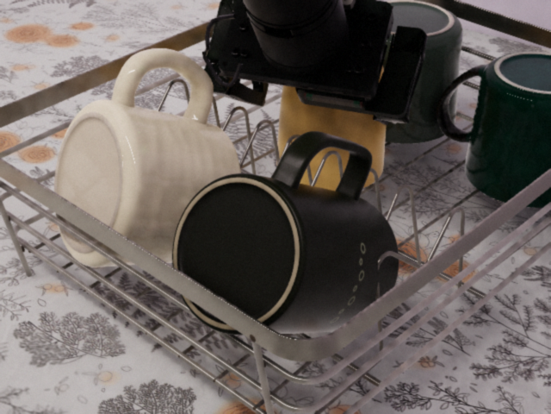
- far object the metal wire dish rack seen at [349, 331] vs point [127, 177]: Point [127, 177]
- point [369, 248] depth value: 54.9 cm
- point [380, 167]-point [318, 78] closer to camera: Point [318, 78]
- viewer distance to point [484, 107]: 70.9 cm
